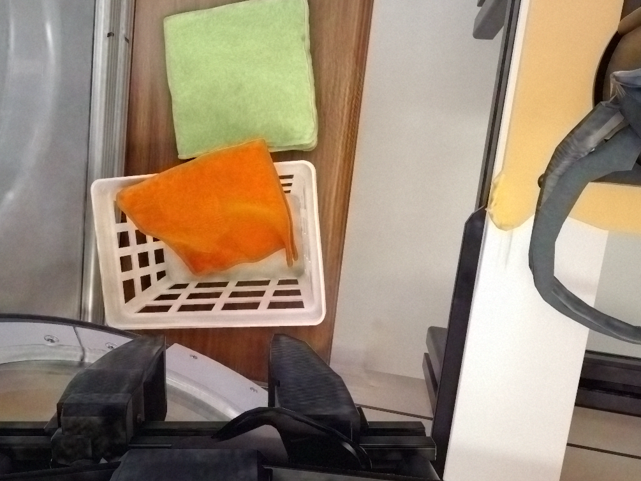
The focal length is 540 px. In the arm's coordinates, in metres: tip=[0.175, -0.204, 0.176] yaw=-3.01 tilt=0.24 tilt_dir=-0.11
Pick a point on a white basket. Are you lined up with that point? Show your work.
White basket: at (310, 280)
Where the gripper would land: (312, 263)
Gap right in the picture ≈ 0.003 m
Gap up in the picture ≈ -0.004 m
Picture right, in the arm's axes = (cos(yaw), sin(yaw)) = (cos(-3.01), sin(-3.01)) = (-0.991, -0.131)
Picture up, in the arm's axes = (-sin(yaw), cos(yaw)) = (0.131, -0.991)
Move = gap right * picture right + gap up * picture up = 0.003 * (-0.991, -0.131) + (-0.004) * (0.131, -0.991) = (-0.003, 0.004) m
Goal = tip + move = (0.175, -0.204) + (-0.003, 0.004) = (0.172, -0.200) m
Length of the move = sqrt((-0.003)^2 + 0.004^2) = 0.005 m
Lined up (within 0.02 m)? 0.005 < 0.02, so yes
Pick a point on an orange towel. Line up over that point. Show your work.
Orange towel: at (208, 228)
Where the gripper would land: (312, 263)
Gap right in the picture ≈ -0.065 m
Gap up in the picture ≈ 0.029 m
Picture right, in the arm's axes = (cos(yaw), sin(yaw)) = (cos(-3.01), sin(-3.01)) = (-0.991, -0.131)
Picture up, in the arm's axes = (-sin(yaw), cos(yaw)) = (0.131, -0.991)
Move = gap right * picture right + gap up * picture up = -0.065 * (-0.991, -0.131) + 0.029 * (0.131, -0.991) = (0.068, -0.020) m
Goal = tip + move = (0.175, -0.204) + (0.068, -0.020) = (0.243, -0.224) m
Length of the move = sqrt(0.068^2 + (-0.020)^2) = 0.071 m
Already lined up (within 0.02 m)? 0.071 >= 0.02, so no
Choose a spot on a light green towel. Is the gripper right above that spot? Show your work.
Light green towel: at (263, 53)
Where the gripper would land: (312, 263)
Gap right in the picture ≈ -0.034 m
Gap up in the picture ≈ 0.147 m
Picture right, in the arm's axes = (cos(yaw), sin(yaw)) = (cos(-3.01), sin(-3.01)) = (-0.991, -0.131)
Picture up, in the arm's axes = (-sin(yaw), cos(yaw)) = (0.131, -0.991)
Move = gap right * picture right + gap up * picture up = -0.034 * (-0.991, -0.131) + 0.147 * (0.131, -0.991) = (0.053, -0.141) m
Goal = tip + move = (0.175, -0.204) + (0.053, -0.141) = (0.228, -0.345) m
Length of the move = sqrt(0.053^2 + (-0.141)^2) = 0.151 m
Lined up (within 0.02 m)? 0.151 >= 0.02, so no
